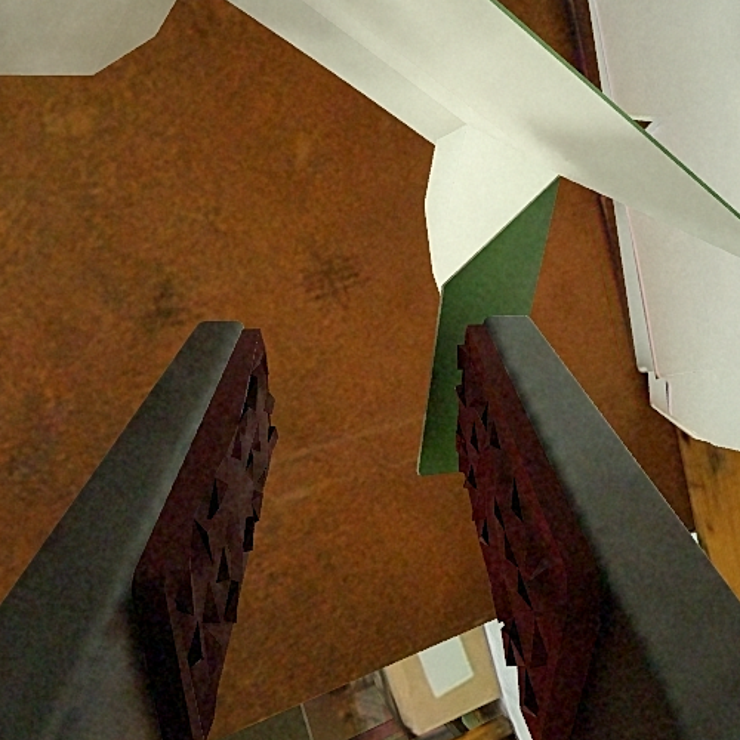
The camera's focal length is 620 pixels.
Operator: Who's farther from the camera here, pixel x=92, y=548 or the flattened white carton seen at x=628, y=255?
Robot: the flattened white carton seen at x=628, y=255
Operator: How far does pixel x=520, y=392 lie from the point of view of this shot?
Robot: approx. 0.056 m
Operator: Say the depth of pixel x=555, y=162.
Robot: approx. 0.087 m
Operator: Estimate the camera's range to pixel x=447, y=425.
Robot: approx. 0.082 m
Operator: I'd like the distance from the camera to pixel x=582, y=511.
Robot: approx. 0.041 m
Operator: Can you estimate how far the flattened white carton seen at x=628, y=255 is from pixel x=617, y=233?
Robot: approx. 0.015 m
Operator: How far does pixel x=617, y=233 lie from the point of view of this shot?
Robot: approx. 0.389 m
